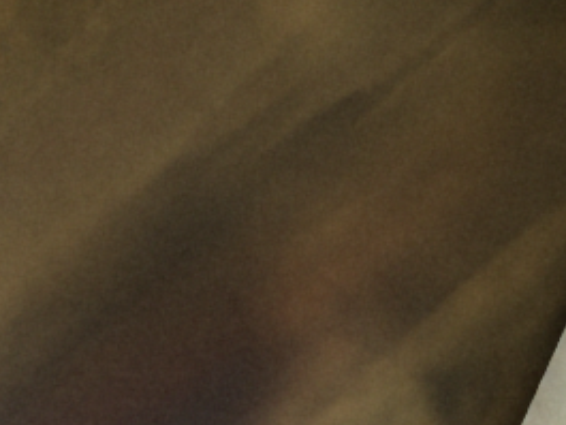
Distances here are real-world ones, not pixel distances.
- distance between the spot at column 208, row 150 and the spot at column 522, row 221: 5.2 centimetres
- the spot at column 323, row 406 depth estimate: 26.7 centimetres
- the spot at column 304, row 135 z-depth: 24.4 centimetres
- the spot at column 479, row 396 depth estimate: 27.0 centimetres
